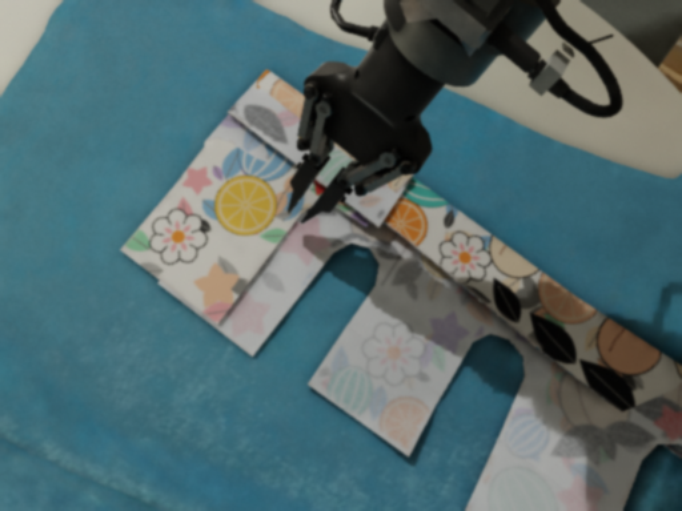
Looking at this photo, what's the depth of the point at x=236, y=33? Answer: 54.8 centimetres
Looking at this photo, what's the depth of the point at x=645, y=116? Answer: 56.7 centimetres
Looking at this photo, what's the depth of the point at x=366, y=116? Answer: 40.2 centimetres
